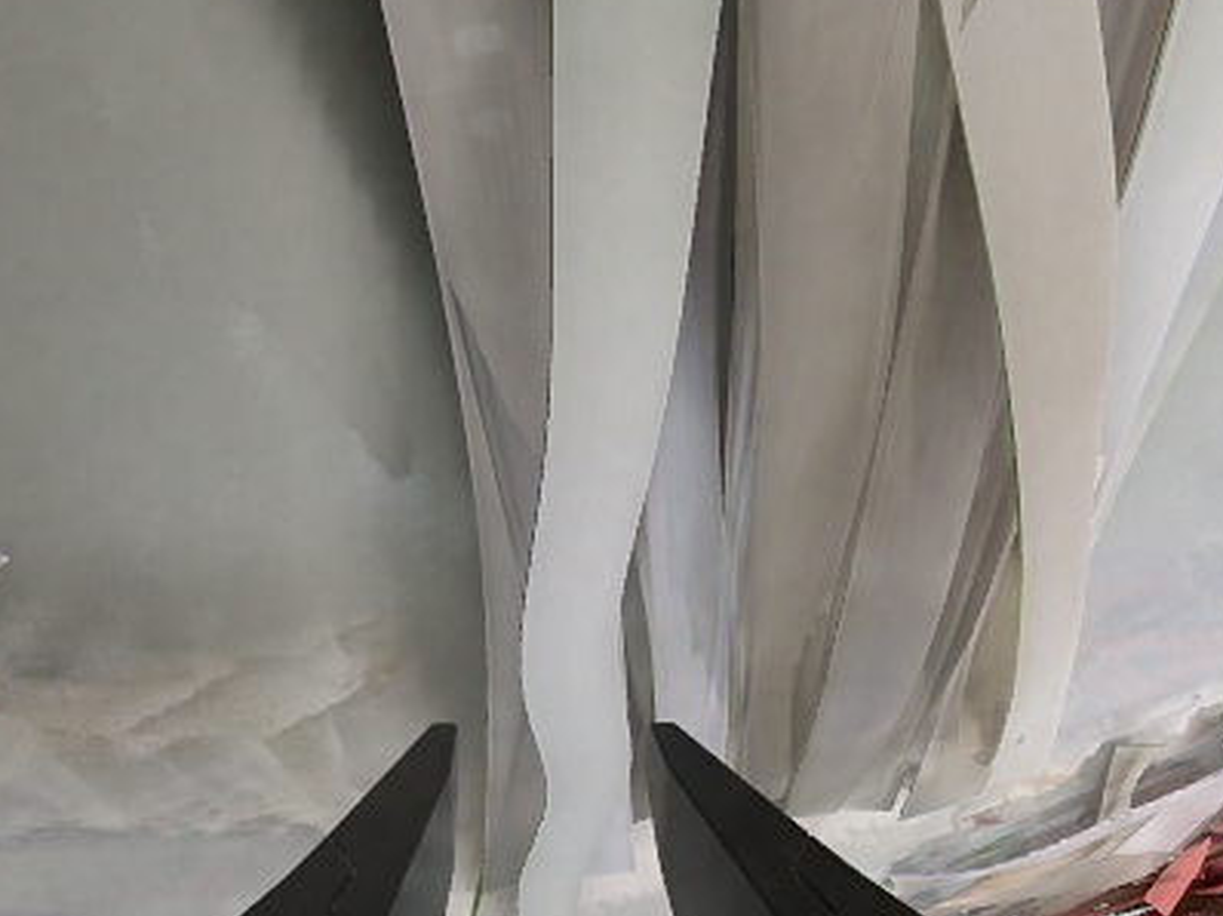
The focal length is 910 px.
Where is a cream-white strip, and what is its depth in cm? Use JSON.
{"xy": [1018, 118], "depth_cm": 10.1}
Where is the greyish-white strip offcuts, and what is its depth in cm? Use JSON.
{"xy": [1120, 769], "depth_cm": 28.6}
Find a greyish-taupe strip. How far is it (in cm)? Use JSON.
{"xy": [941, 413], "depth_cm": 13.4}
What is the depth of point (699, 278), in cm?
12.3
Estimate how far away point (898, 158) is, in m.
0.10
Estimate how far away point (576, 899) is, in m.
0.26
